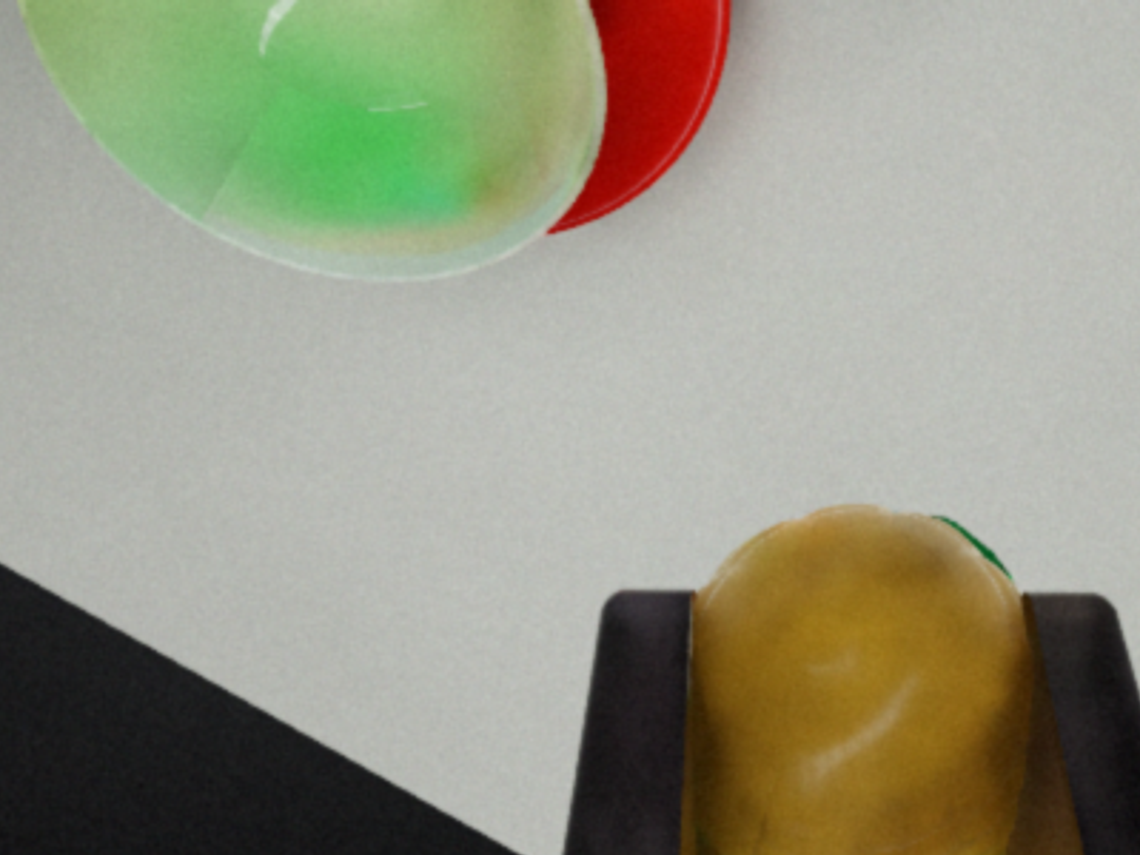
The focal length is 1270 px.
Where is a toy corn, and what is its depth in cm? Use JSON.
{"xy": [867, 648], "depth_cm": 8.0}
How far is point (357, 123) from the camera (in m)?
0.22
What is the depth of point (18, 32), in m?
0.23
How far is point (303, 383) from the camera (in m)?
0.29
